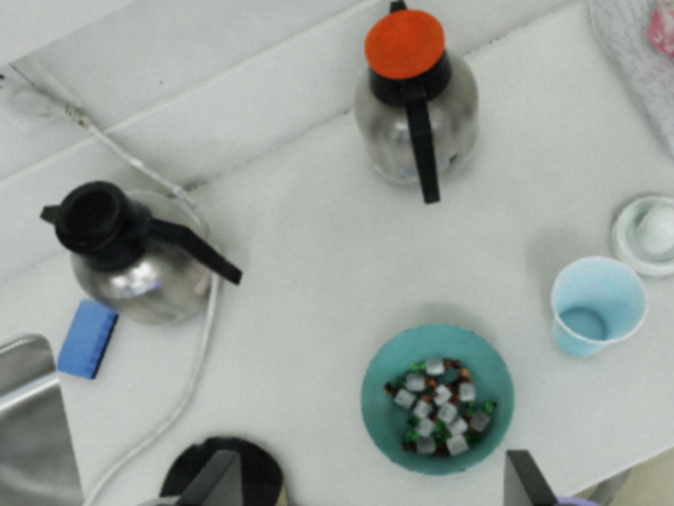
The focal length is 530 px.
estimated depth of the blue plastic cup = 64 centimeters
the teal bowl near (488,371) breadth = 17 centimeters
the blue plastic cup width, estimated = 9 centimeters
estimated depth of the steel carafe near (150,253) = 63 centimeters
